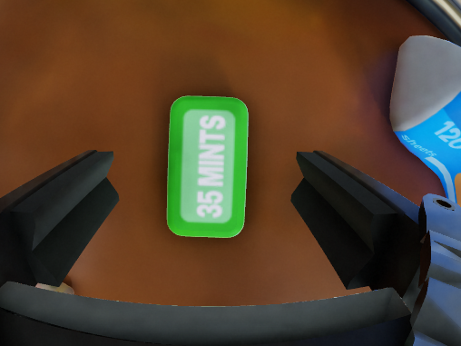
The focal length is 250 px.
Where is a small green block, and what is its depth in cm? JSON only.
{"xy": [198, 140], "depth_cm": 13.4}
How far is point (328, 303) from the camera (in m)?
0.024
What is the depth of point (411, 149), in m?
0.147
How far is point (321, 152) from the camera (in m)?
0.090
